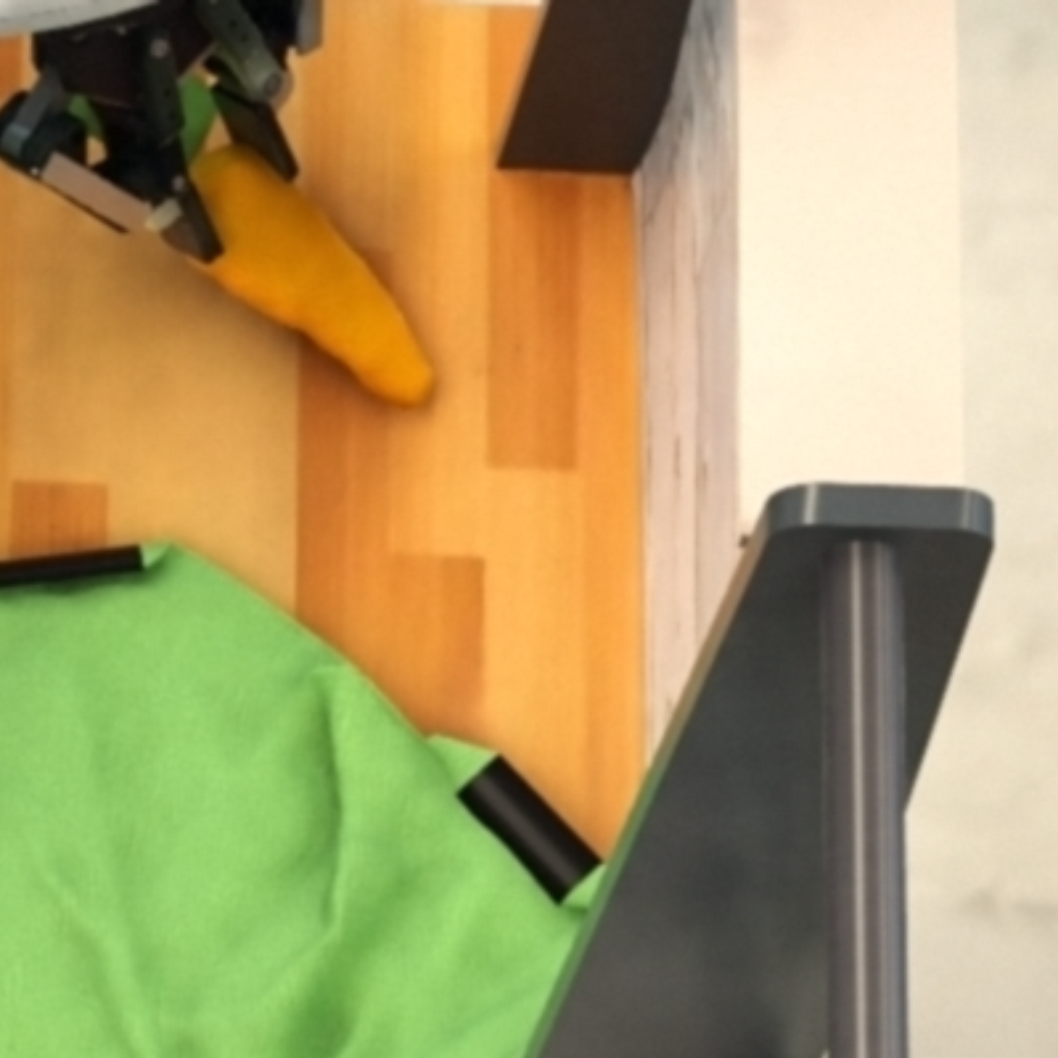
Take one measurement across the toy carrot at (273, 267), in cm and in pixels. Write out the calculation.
True size ≈ 3.7 cm
Opposite edges: (241, 297), (327, 219)
Size in the image = √((327 − 241)² + (297 − 219)²) = 116 px
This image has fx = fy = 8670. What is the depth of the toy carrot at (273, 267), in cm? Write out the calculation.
Distance = focal length × true size ÷ size in the image = 8670 × 3.7 ÷ 116 = 276.5 cm
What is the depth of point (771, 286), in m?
2.269
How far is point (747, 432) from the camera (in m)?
2.253
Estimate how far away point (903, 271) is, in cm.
227.1
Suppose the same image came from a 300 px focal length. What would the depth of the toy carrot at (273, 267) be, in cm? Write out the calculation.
Distance = focal length × true size ÷ size in the image = 300 × 3.7 ÷ 116 = 9.6 cm
